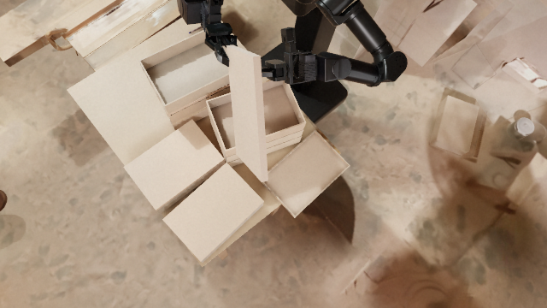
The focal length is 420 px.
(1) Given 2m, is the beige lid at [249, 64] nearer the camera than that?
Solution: Yes
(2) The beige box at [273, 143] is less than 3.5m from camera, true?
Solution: Yes
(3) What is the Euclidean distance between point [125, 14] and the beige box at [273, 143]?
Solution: About 1.03m
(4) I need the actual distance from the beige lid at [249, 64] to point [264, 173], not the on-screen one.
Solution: About 0.31m
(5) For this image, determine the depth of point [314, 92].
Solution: About 2.74m
